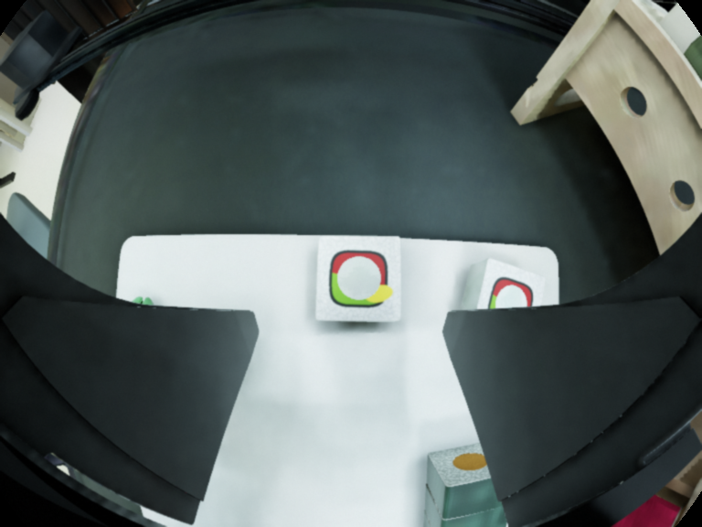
How far is pixel (422, 177) to pixel (290, 336)? (Unit: cm) Just the number.
11.5

How far is pixel (388, 387) to pixel (210, 204)? (Unit: cm) Just the number.
14.5

How far is pixel (101, 252) to pixel (164, 279)? (Unit: cm) Just the number.
7.4

Work out how far pixel (164, 279) is from the camera's viewpoint. (Unit: cm) Just the number.
14.3

From the camera, how far is pixel (422, 177)? (Unit: cm) Just the number.
16.0

Please tell me the depth of pixel (388, 387) as seen from the camera. (Unit: cm) Just the number.
13.6

